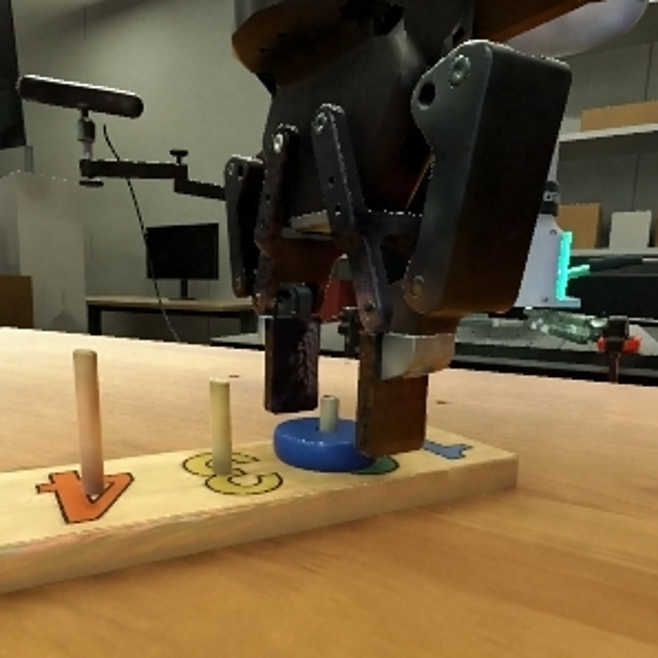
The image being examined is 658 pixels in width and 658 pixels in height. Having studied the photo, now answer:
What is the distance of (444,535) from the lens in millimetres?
167

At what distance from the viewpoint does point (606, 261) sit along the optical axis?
697mm

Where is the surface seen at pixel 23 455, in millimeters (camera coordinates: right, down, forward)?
(-129, 54, 212)

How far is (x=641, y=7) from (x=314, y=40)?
2.011ft

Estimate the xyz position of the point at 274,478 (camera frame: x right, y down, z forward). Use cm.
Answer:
(-1.9, 4.8, 17.2)

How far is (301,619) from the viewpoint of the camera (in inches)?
4.65

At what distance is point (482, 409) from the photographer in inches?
13.64

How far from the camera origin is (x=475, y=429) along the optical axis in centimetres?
29.7

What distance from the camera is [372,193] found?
0.549ft

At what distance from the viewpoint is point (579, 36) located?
0.66 metres

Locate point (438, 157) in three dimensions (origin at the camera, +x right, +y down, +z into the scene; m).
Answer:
(0.023, -0.038, 0.137)

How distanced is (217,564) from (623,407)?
0.31m

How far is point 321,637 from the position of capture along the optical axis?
113 millimetres

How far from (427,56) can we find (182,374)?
1.055ft

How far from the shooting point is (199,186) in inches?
38.61
